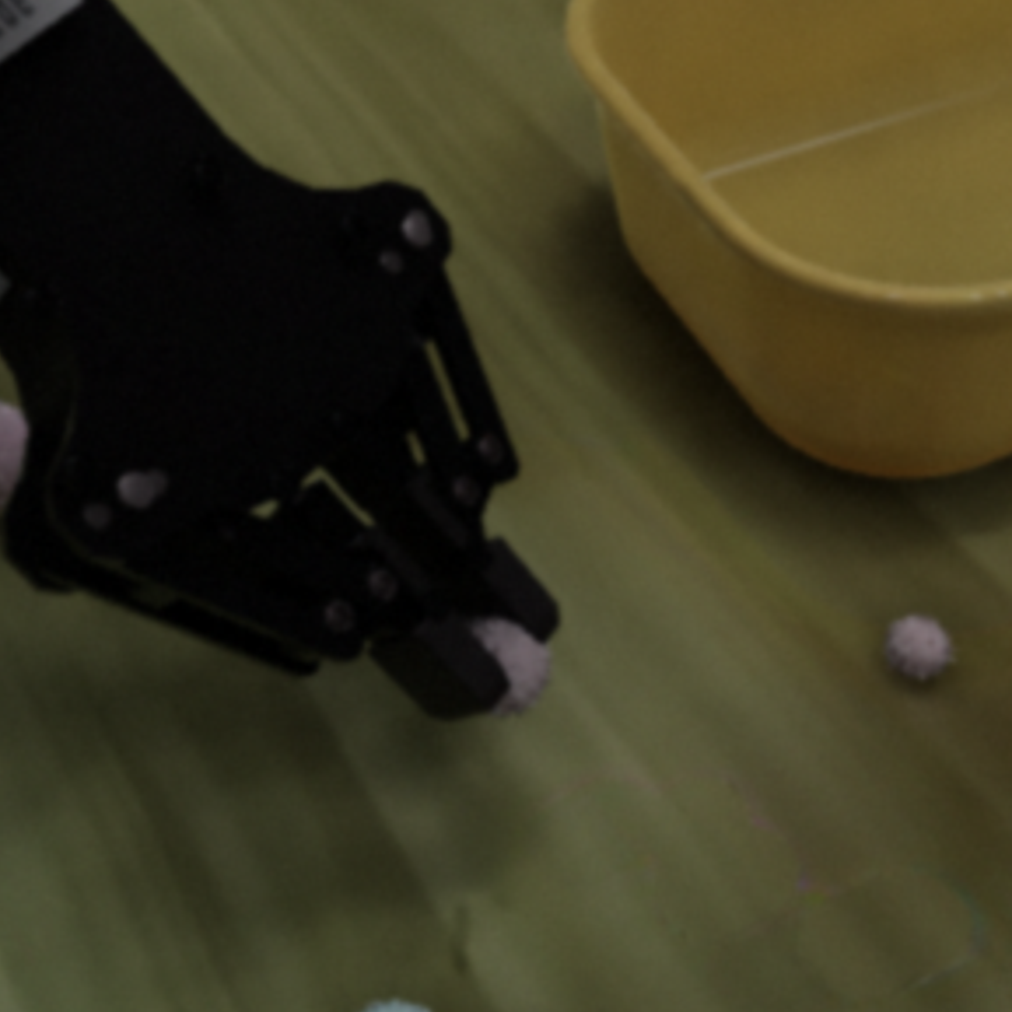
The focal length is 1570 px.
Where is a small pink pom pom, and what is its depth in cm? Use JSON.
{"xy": [523, 656], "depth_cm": 27.3}
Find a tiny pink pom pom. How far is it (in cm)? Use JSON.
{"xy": [922, 642], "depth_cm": 32.9}
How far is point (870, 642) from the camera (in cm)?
34.3
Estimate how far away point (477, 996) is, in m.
0.292
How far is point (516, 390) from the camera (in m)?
0.395
